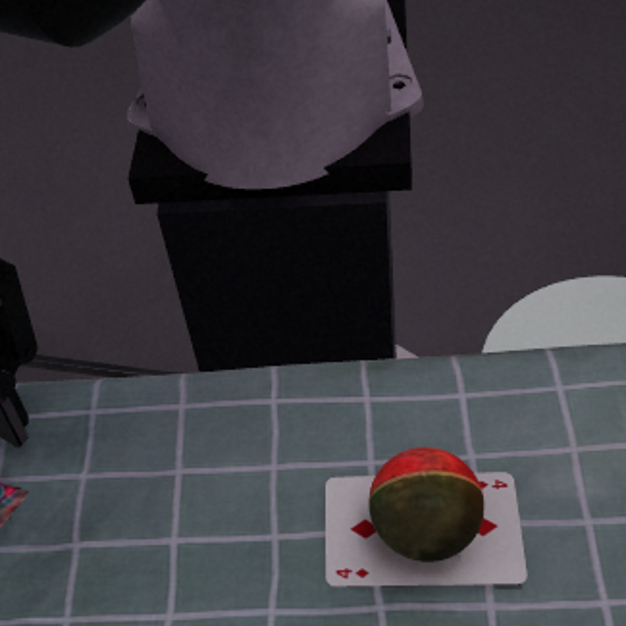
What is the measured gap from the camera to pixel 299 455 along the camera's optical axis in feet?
1.687

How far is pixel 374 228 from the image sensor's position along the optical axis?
25.46 inches

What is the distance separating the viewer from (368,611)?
17.98 inches

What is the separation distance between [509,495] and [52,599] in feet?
0.705

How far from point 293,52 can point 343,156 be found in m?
0.078

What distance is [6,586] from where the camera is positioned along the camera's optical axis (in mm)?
478

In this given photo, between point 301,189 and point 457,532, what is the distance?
26.7 cm

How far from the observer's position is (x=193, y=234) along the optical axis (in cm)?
65.5

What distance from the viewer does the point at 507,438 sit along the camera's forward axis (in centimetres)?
51.3

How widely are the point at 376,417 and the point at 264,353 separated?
0.739 ft

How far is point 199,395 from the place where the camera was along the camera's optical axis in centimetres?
54.0

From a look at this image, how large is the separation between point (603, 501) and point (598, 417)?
4.6 cm

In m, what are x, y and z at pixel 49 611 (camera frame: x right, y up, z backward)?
(-0.120, -0.137, -0.468)

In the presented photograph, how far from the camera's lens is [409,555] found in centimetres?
44.8

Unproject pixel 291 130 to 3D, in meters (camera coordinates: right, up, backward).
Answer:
(-0.013, 0.105, -0.604)

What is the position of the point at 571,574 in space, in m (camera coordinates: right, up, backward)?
(0.111, -0.114, -0.464)

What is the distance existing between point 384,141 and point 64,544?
0.993 feet

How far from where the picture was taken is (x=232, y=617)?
0.458 meters
